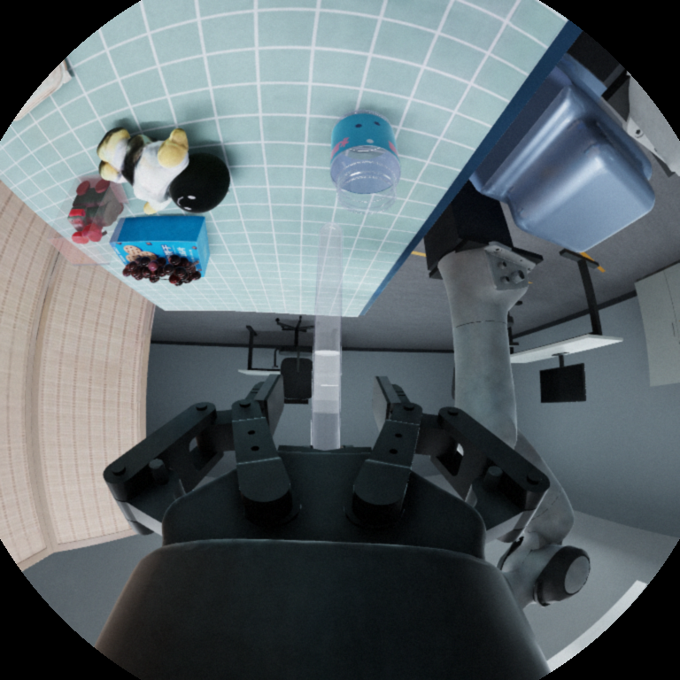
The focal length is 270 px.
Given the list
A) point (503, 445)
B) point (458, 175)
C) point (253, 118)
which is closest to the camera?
point (503, 445)

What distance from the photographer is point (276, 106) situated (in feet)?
0.632

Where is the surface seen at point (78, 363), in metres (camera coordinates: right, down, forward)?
(-0.926, 0.083, 0.640)

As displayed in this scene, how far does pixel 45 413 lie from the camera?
0.487m

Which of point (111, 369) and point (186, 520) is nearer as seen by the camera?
point (186, 520)

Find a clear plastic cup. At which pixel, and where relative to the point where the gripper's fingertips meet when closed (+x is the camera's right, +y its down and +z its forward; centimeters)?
(369,164), offset (3.1, -17.2, 3.6)

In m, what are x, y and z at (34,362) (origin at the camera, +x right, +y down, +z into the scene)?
(-0.986, 0.073, 0.467)

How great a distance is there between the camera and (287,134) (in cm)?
23.0

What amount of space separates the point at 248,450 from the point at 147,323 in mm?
1191

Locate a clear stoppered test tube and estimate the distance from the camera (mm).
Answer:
(326, 349), 168 mm

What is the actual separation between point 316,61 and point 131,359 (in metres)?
1.142

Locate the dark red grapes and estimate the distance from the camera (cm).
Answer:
(133, 268), 35.8 cm

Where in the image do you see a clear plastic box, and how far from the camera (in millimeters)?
(88, 240), 212 millimeters

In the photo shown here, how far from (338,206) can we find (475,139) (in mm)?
213

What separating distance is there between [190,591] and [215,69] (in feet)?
1.013

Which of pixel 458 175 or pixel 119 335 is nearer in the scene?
pixel 458 175

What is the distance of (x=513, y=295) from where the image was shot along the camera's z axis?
1.452ft

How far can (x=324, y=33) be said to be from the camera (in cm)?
11.6

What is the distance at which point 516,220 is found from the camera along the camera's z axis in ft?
1.090

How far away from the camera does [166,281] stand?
594 mm

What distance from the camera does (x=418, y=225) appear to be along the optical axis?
39.9 centimetres
